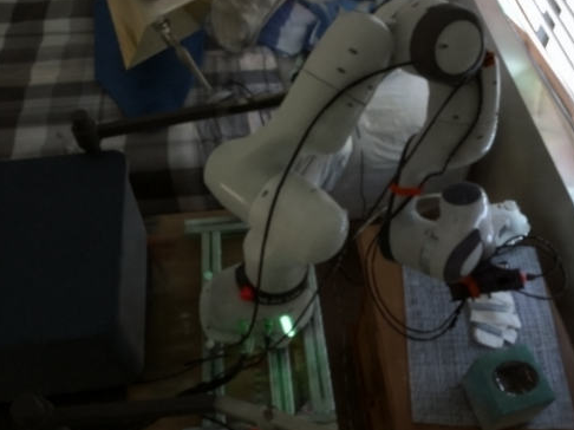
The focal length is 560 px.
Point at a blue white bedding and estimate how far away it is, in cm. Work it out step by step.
Location: (286, 26)
Opposite edges: (276, 54), (303, 6)
Span in the image = √((303 − 276)² + (54 − 6)²) = 55 px
Actual span ≈ 17.2 cm
Distance from the camera = focal length × actual span ÷ span in the image = 560 × 17.2 ÷ 55 = 175.1 cm
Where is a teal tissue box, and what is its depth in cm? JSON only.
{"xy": [511, 398], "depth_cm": 103.9}
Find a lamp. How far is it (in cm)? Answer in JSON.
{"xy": [145, 2], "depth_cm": 134.9}
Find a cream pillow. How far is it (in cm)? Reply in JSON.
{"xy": [247, 4], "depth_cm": 172.7}
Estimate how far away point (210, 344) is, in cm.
106.7
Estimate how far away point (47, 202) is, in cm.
101.2
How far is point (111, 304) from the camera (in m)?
0.891
